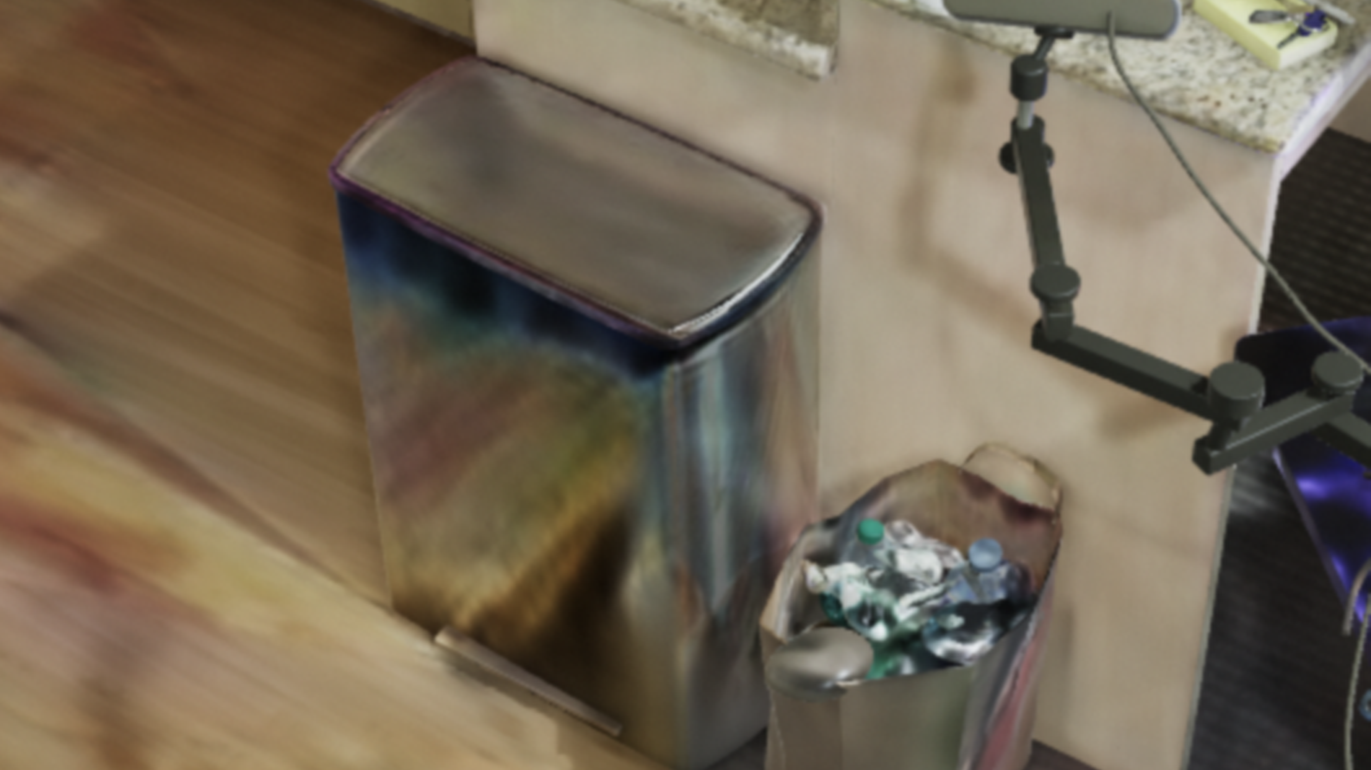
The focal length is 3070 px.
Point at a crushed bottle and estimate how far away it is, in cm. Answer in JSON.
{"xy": [1012, 582], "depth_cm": 316.2}
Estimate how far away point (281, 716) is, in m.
3.517
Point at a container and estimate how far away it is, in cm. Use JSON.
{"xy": [828, 657], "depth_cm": 301.9}
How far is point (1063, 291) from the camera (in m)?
2.142
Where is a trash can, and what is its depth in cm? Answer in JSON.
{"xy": [659, 330], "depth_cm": 296.7}
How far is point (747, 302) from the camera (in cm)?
299.0
